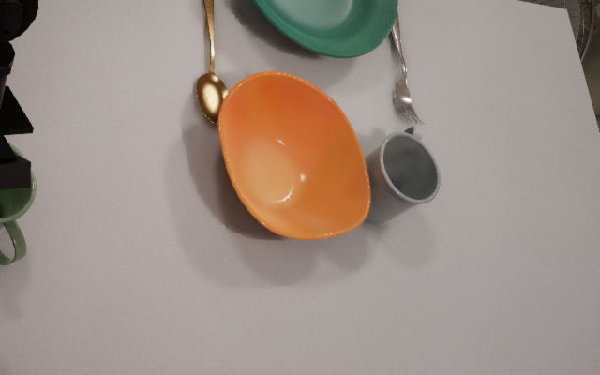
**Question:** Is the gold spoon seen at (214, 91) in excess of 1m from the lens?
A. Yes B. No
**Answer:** A

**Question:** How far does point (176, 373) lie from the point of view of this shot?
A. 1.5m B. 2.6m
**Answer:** A

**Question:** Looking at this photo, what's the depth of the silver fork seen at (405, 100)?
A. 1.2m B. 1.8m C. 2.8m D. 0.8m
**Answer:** B

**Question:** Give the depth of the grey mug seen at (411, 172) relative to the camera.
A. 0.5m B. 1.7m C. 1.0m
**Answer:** B

